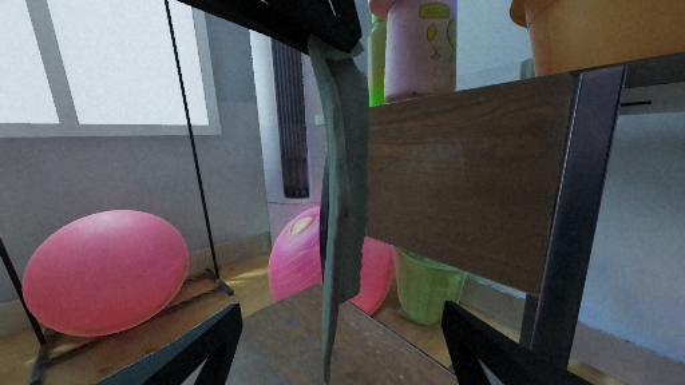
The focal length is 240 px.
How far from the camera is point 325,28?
0.10m

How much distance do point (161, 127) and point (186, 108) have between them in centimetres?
21.4

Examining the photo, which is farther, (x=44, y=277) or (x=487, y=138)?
(x=44, y=277)

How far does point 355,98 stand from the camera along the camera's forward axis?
13.2 cm

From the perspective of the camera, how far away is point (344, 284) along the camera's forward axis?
204mm

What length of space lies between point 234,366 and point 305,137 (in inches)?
36.25

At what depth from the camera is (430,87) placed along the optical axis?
1.096ft

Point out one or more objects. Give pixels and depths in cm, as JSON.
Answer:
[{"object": "pink ball", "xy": [147, 258], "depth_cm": 85.7}, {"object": "black metal stand", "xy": [44, 348], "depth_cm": 83.6}]

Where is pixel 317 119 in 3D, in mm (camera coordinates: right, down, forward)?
(-59, -173, 567)

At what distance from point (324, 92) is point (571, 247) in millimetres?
232

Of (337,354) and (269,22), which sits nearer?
(269,22)

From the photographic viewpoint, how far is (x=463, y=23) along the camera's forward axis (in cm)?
85.9

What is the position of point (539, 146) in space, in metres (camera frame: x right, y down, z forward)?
(0.176, -0.041, 0.213)

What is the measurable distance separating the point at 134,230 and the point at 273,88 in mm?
774

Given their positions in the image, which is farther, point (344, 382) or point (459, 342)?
point (344, 382)

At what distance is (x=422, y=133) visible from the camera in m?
0.30

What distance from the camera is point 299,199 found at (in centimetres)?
115.2

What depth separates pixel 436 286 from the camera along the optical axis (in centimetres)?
83.4
